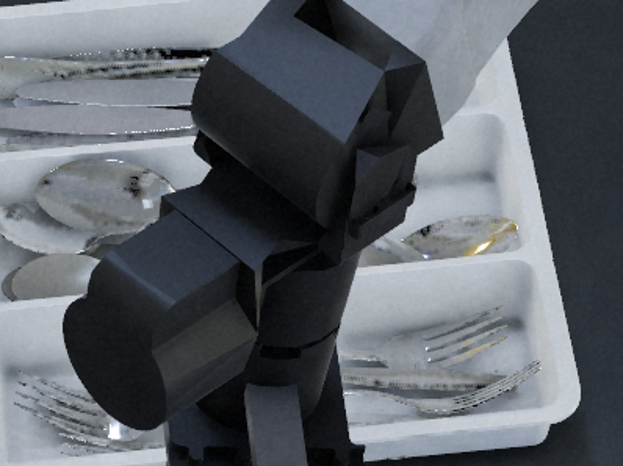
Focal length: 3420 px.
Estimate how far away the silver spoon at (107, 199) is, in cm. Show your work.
Real size ≈ 3.9 cm
Opposite edges: (107, 158), (107, 234)
Size in pixels = 234 − 158 = 76 px
Depth = focal length × real size / size in pixels = 3420 × 3.9 / 76 = 175.5 cm
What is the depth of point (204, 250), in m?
1.273
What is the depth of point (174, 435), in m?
1.373
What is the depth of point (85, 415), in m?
1.638
